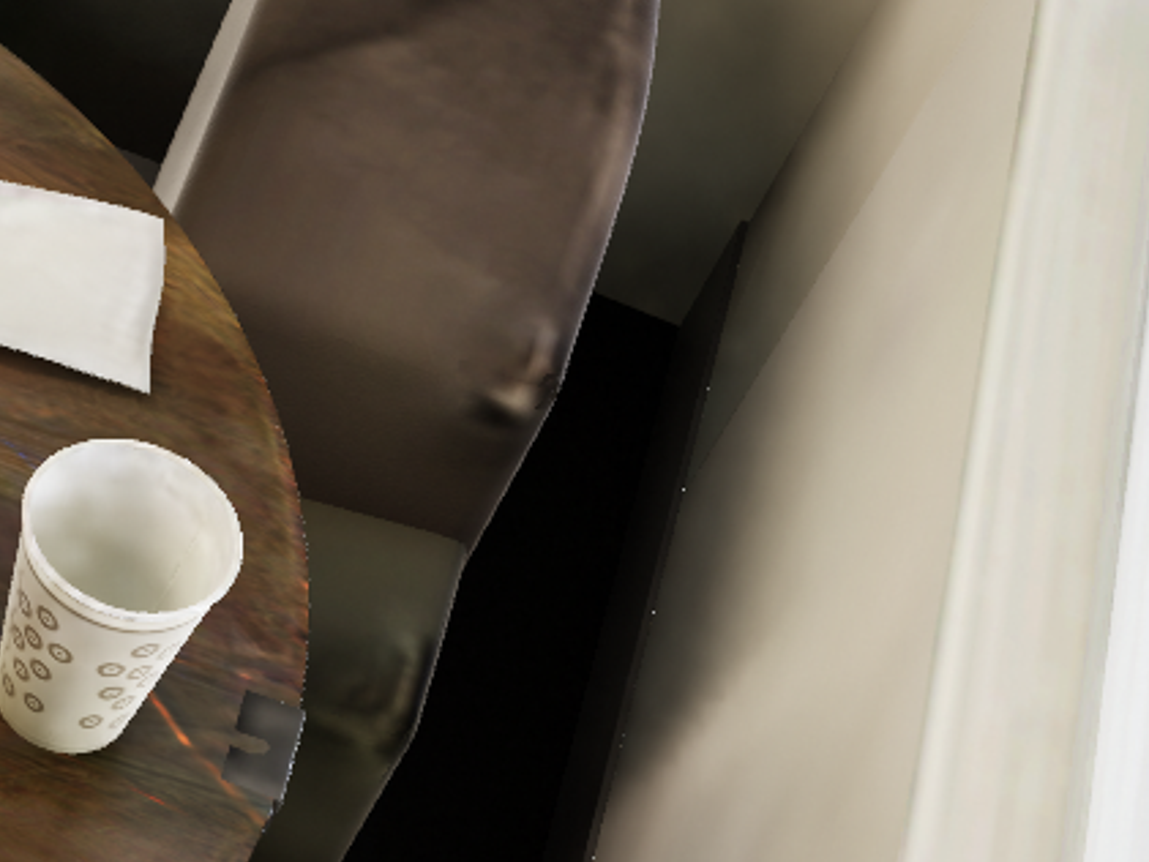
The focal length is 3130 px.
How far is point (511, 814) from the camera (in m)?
2.706
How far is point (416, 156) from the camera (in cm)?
204.3
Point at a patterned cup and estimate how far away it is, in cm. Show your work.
Location: (121, 590)
Opposite edges: (22, 536), (177, 652)
Size in pixels = sqrt((177 - 22)^2 + (652 - 536)^2) = 194 px
Physical size: about 8.2 cm
Distance from the camera = focal length * physical size / size in pixels = 3130 * 8.2 / 194 = 132.3 cm
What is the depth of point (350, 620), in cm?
201.6
